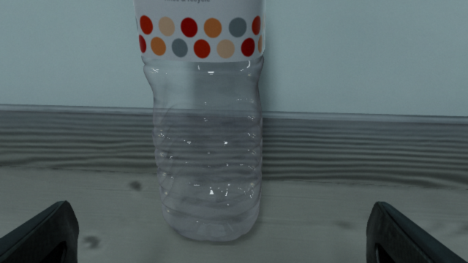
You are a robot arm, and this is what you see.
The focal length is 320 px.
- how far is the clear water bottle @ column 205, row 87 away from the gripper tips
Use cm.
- 6.5 cm
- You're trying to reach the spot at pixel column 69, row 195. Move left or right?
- left
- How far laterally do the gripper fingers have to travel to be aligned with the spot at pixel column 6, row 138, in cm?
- 18.7 cm to the left
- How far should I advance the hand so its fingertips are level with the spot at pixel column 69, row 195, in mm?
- 100 mm
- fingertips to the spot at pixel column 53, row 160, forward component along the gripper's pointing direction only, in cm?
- 14.2 cm
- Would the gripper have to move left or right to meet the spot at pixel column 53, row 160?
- left
